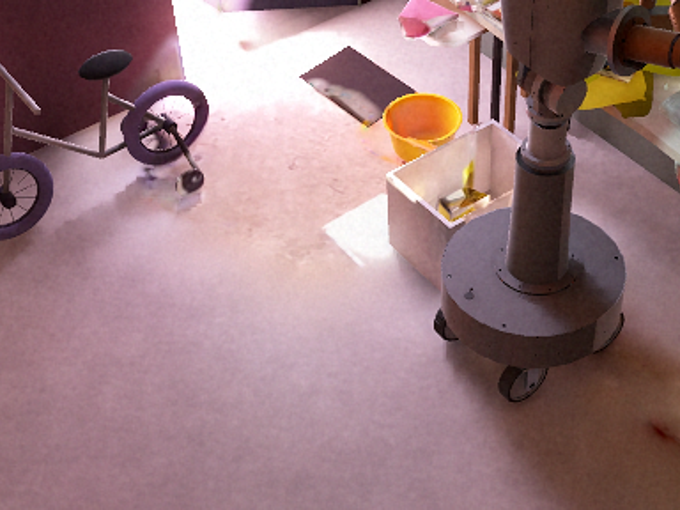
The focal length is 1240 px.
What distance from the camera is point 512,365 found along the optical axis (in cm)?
360.3

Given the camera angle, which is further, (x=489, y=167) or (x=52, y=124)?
(x=52, y=124)

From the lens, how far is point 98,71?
4.15 meters

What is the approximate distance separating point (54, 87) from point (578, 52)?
91.06 inches

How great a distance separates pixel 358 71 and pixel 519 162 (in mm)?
1680

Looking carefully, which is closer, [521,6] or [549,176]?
[521,6]

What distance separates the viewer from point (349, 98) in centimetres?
483.8

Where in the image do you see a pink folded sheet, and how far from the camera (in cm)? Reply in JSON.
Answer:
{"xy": [420, 15], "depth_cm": 409.1}

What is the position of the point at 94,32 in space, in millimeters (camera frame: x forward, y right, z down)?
(4570, -903, -819)

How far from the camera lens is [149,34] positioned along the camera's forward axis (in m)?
4.72

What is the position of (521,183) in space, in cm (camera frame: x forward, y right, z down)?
(340.0, 49.6, -19.6)

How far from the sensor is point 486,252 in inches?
147.19

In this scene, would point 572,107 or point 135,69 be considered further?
point 135,69

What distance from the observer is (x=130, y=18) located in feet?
15.18

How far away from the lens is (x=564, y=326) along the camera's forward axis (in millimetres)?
3514

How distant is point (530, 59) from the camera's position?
309.2 cm

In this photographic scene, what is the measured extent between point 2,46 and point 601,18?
2.32 metres

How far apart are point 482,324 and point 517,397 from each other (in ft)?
1.04
